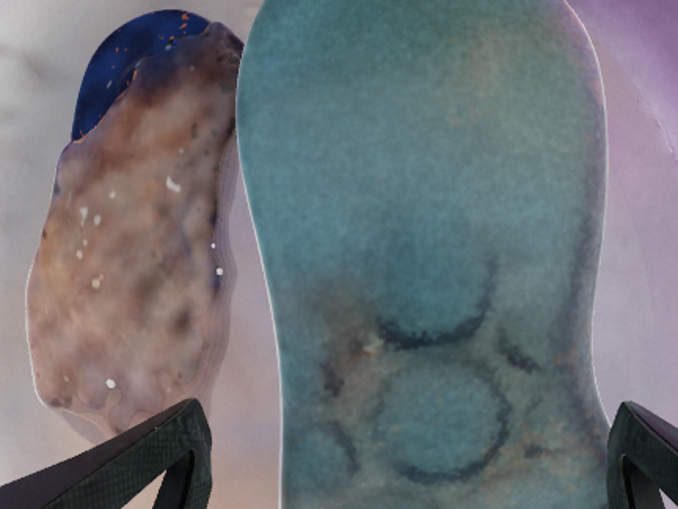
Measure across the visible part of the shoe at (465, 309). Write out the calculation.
True size ≈ 7.9 cm
Endpoints: (271, 317), (594, 304)
Size in the image = sqrt((594 - 271)^2 + (317 - 304)^2) = 323 px
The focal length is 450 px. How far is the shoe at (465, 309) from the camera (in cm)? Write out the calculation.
Distance = focal length * true size / size in the image = 450 * 7.9 / 323 = 11.0 cm
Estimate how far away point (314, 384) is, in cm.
10.5
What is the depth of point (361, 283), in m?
0.104
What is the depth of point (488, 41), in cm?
10.2
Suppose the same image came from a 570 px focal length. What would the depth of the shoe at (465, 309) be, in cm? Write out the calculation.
Distance = focal length * true size / size in the image = 570 * 7.9 / 323 = 13.9 cm
